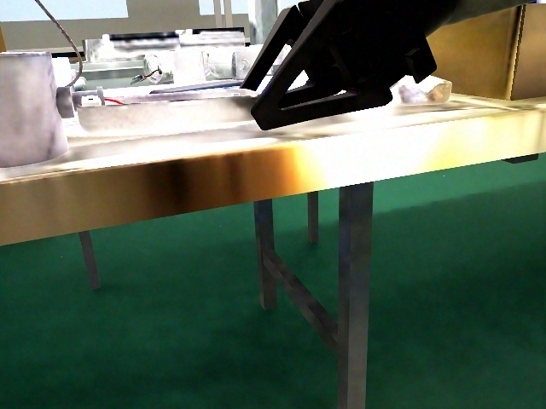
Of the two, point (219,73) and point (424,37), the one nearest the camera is point (424,37).
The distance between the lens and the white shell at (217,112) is 256 mm.
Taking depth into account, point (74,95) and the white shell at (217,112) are 76 mm apart.
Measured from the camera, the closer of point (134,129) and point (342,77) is point (134,129).
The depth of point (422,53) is 255 mm.
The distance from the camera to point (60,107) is 238 mm.
